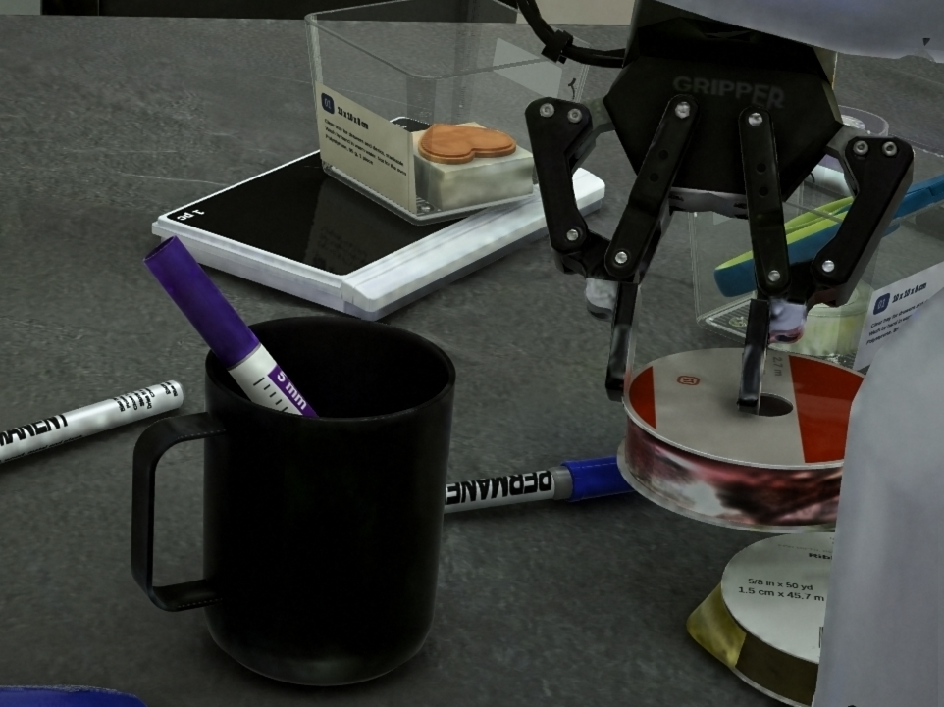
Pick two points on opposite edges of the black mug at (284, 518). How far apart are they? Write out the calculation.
Actual span: about 12.3 cm
Endpoints: (270, 677), (303, 316)
Span in the image = sqrt((303 - 270)^2 + (677 - 316)^2) = 363 px
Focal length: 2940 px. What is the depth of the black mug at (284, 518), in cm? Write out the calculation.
Distance from the camera = focal length * actual span / span in the image = 2940 * 12.3 / 363 = 99.6 cm
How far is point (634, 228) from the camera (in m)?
1.03
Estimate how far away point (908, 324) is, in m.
0.53
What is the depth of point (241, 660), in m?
0.98
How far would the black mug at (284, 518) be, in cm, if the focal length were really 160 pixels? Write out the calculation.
Distance from the camera = focal length * actual span / span in the image = 160 * 12.3 / 363 = 5.4 cm
